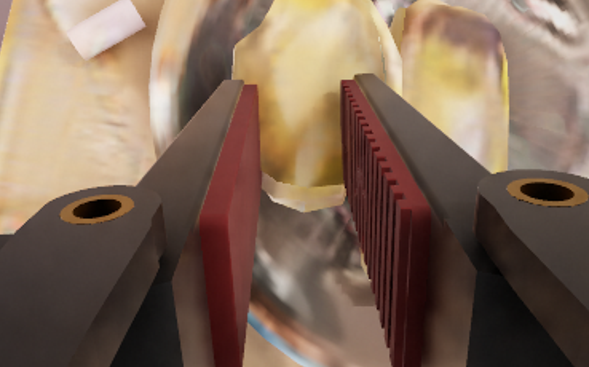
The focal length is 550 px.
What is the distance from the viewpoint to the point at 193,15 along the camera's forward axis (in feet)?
0.482

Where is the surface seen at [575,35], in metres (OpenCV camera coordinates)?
(0.080, -0.042, 0.162)

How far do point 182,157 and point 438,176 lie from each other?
33 millimetres

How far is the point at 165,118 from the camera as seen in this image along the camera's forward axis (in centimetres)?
13.9

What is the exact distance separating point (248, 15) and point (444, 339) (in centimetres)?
13.1

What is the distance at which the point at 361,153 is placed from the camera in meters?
0.090

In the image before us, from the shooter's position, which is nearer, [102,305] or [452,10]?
[102,305]

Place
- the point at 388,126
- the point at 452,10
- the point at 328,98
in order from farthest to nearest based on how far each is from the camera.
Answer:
1. the point at 452,10
2. the point at 328,98
3. the point at 388,126

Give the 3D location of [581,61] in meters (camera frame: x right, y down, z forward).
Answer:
(0.082, -0.035, 0.161)

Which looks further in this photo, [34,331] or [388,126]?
[388,126]

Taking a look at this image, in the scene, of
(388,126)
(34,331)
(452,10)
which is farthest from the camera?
(452,10)

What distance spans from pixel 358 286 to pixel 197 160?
3.56 inches

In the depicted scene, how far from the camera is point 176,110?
141 millimetres

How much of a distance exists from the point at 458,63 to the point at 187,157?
9.5 cm

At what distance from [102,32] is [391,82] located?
8.6 centimetres

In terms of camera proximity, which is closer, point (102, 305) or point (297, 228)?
point (102, 305)

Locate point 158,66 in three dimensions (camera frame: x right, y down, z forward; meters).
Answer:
(-0.035, -0.030, 0.140)

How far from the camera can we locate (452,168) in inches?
2.56

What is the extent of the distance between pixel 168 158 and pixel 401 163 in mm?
30

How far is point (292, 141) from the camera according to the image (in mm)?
122

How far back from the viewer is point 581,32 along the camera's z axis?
162 mm

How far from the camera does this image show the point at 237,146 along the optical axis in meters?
0.079

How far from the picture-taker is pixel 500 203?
0.144 feet
